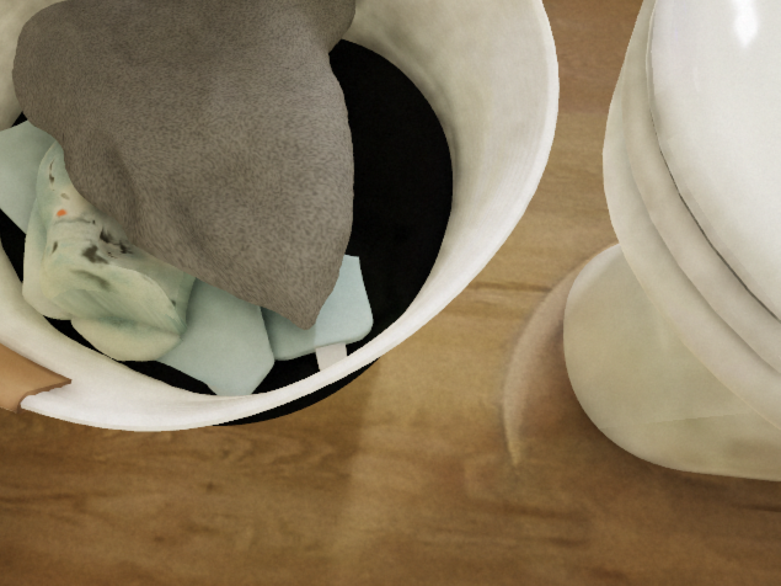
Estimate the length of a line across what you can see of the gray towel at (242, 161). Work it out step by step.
Actual size ~ 17.7 cm
Edges: (63, 160), (353, 162)
Size in the image = sqrt((353 - 63)**2 + (162 - 160)**2) = 290 px
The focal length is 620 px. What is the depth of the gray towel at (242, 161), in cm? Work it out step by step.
Depth = focal length * actual size / size in the image = 620 * 17.7 / 290 = 37.8 cm
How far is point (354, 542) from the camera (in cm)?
57.3
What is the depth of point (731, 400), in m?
0.45
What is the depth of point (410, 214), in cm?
45.8
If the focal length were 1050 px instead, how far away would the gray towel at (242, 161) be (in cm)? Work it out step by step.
Depth = focal length * actual size / size in the image = 1050 * 17.7 / 290 = 64.1 cm
